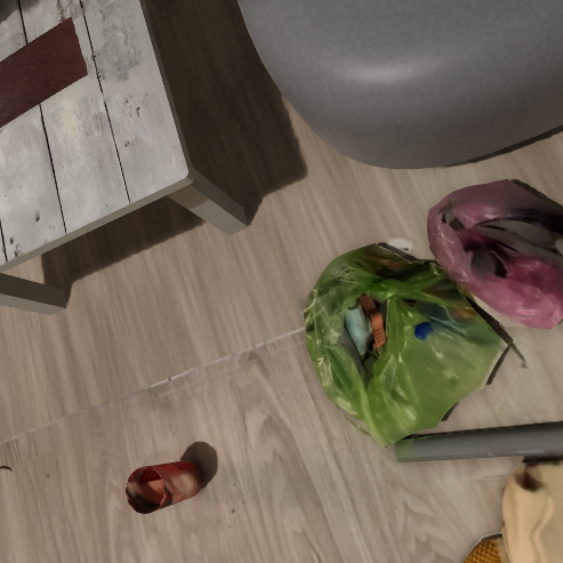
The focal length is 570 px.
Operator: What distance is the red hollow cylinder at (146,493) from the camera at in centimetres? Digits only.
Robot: 77.5
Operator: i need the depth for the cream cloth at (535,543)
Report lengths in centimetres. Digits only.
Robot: 62.9
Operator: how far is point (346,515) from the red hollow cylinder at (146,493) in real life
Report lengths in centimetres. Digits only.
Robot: 27.3
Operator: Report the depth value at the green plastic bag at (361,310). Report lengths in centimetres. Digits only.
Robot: 74.2
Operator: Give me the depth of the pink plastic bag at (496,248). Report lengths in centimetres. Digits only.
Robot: 67.9
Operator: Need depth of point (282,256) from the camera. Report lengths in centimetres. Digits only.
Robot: 85.3
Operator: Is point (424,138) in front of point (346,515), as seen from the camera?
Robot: yes
